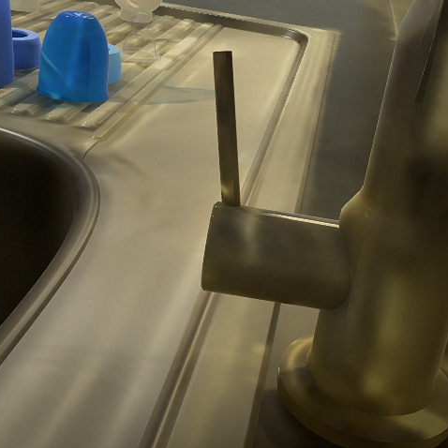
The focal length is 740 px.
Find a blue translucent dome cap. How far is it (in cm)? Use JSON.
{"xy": [67, 67], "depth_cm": 48.1}
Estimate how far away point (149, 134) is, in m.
0.46
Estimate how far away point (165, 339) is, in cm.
26.5
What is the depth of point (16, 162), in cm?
43.1
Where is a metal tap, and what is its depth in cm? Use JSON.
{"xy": [242, 245], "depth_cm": 20.8}
